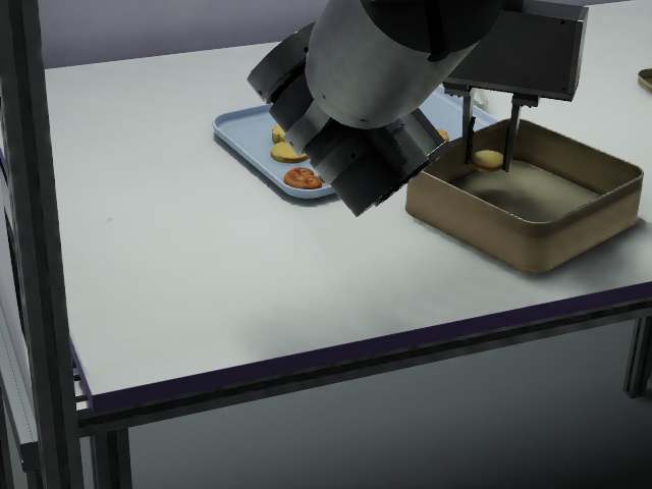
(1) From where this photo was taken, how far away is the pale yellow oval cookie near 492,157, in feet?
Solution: 4.4
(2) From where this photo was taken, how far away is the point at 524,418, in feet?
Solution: 7.3
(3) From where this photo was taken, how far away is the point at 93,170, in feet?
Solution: 4.5
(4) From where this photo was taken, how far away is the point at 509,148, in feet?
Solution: 4.3
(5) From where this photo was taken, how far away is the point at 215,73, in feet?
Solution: 5.3
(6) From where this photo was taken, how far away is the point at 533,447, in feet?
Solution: 7.1
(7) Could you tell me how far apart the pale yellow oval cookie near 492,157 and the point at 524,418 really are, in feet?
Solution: 3.3
